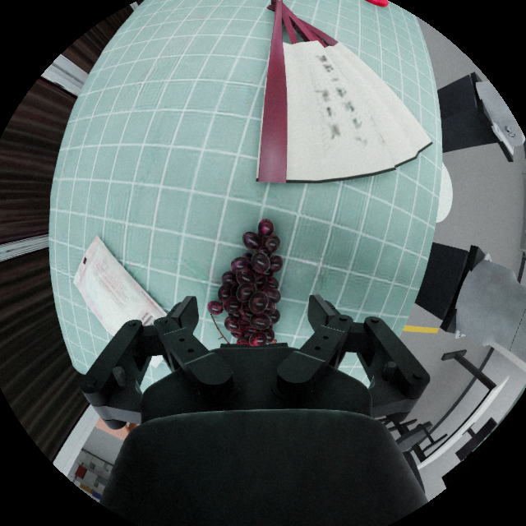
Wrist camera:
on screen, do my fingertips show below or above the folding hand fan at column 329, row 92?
below
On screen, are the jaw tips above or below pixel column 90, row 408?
above
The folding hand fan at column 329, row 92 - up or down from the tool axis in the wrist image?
up
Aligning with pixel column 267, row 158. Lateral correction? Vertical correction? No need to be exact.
right by 2 centimetres and up by 13 centimetres
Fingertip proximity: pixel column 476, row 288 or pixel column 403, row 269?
pixel column 403, row 269
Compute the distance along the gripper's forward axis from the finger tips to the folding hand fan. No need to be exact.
4 centimetres
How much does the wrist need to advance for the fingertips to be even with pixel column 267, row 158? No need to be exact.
5 centimetres
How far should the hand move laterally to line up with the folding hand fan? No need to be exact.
right by 8 centimetres
